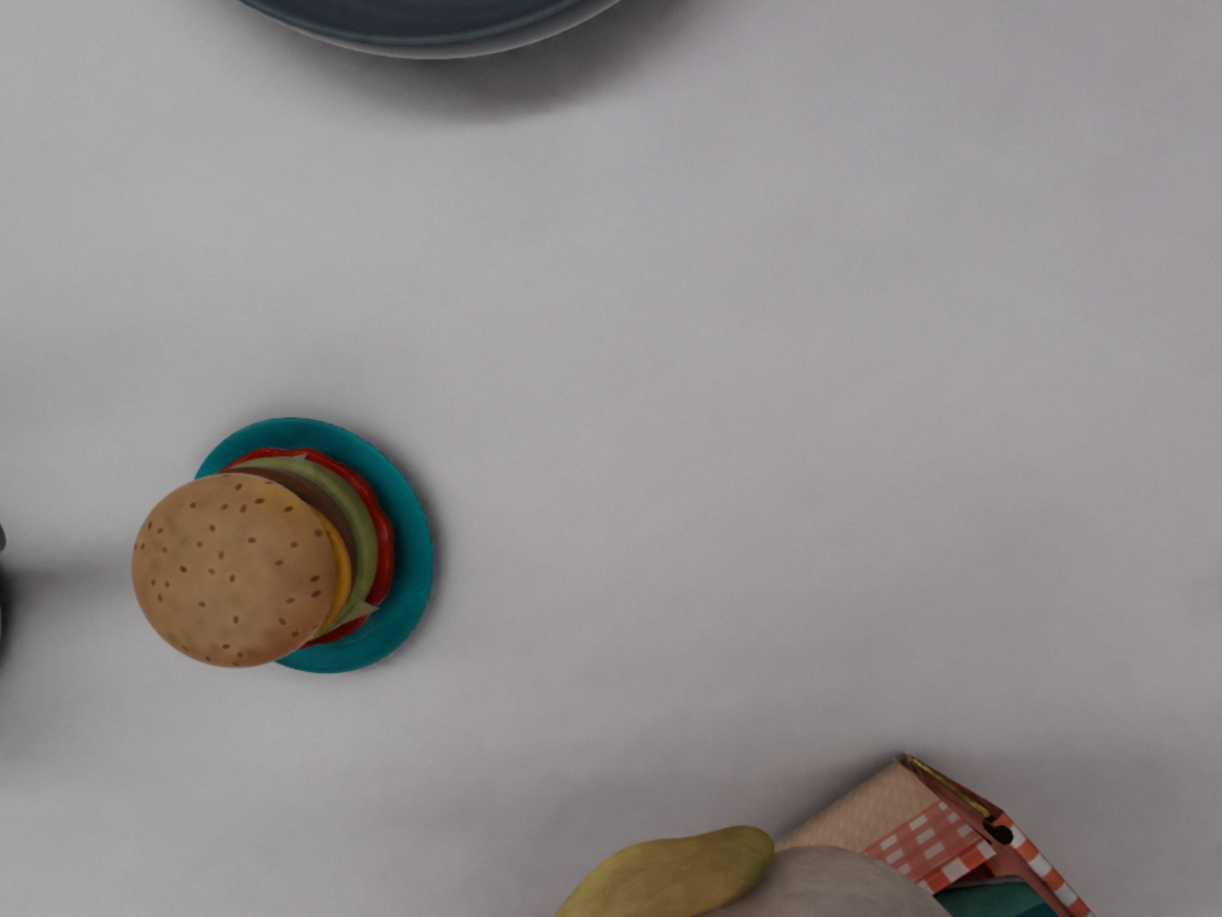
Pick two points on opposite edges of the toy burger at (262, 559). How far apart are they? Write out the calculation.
Real size ≈ 6.5 cm
Edges: (220, 470), (305, 647)
Size in pixels = √((305 - 220)² + (647 - 470)²) = 196 px
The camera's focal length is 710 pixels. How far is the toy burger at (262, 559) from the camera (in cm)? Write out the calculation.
Depth = focal length · real size / size in pixels = 710 · 6.5 / 196 = 23.5 cm
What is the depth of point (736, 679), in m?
0.282
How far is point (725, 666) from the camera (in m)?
0.282
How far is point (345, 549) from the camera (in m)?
0.244
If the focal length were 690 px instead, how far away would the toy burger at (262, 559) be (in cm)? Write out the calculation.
Depth = focal length · real size / size in pixels = 690 · 6.5 / 196 = 22.9 cm
